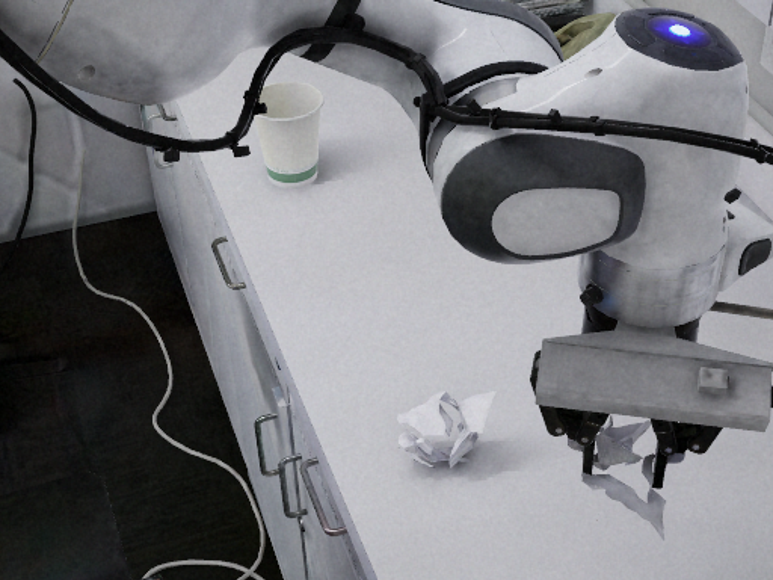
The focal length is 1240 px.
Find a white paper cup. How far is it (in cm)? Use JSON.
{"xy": [296, 147], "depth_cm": 146.4}
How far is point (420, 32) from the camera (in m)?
0.725
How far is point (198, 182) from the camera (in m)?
1.871
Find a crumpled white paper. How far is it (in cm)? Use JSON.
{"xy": [616, 452], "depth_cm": 88.9}
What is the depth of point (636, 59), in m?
0.645
